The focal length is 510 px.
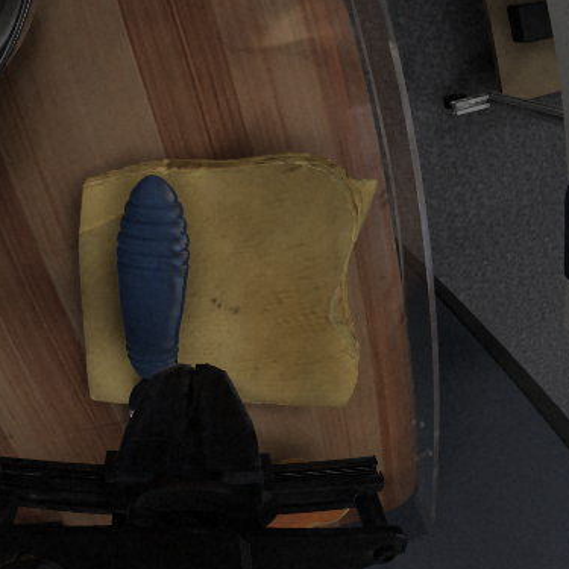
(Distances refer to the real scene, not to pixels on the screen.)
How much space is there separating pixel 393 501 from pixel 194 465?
0.22m

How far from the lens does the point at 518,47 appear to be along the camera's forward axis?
692mm

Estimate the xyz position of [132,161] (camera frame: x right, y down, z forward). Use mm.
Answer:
(-55, -45, 173)

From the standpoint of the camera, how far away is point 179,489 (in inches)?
3.99

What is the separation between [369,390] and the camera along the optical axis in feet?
0.80

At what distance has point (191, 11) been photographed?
15.4cm

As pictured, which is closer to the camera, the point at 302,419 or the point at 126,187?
the point at 126,187

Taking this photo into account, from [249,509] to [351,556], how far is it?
0.03 metres

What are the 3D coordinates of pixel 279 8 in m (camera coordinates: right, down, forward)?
(0.001, -0.096, 0.159)

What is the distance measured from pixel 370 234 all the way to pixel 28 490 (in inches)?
6.12

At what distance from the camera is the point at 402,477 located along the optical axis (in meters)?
0.28

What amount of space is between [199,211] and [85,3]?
86 mm

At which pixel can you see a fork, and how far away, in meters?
[150, 342], 0.179 meters

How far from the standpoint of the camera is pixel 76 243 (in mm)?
183

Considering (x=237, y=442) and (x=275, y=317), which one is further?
(x=275, y=317)

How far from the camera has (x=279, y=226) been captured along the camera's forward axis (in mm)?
168

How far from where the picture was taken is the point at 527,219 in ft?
3.07

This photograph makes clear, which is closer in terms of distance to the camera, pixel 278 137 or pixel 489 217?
pixel 278 137
